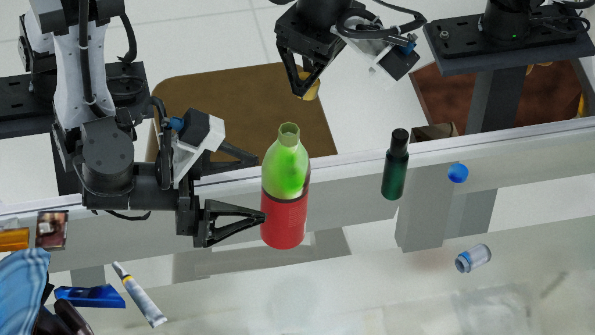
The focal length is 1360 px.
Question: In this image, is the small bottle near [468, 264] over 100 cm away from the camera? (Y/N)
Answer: Y.

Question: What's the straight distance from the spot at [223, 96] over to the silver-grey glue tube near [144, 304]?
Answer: It's about 75 cm.

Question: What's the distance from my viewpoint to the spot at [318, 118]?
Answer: Maybe 224 cm.

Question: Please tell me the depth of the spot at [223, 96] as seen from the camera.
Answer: Approximately 227 cm.

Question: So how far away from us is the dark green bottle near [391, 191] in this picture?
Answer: 169 cm or so.

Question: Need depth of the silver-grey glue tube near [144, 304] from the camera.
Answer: About 157 cm from the camera.

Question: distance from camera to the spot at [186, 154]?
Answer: About 155 cm.

